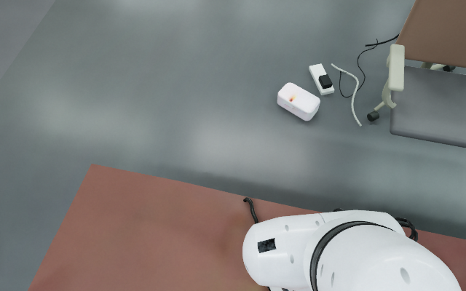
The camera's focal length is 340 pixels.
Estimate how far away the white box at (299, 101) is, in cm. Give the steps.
Physical size: about 23.7 cm
Edge pixels: (279, 90), (316, 111)
Size in pixels = sqrt((316 - 279)^2 + (111 - 90)^2) = 43 px
Distance = focal length * physical size / size in pixels = 340 * 23.7 / 43 = 187.4 cm
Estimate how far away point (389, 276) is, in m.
0.263
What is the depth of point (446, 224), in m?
1.619
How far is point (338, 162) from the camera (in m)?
1.809
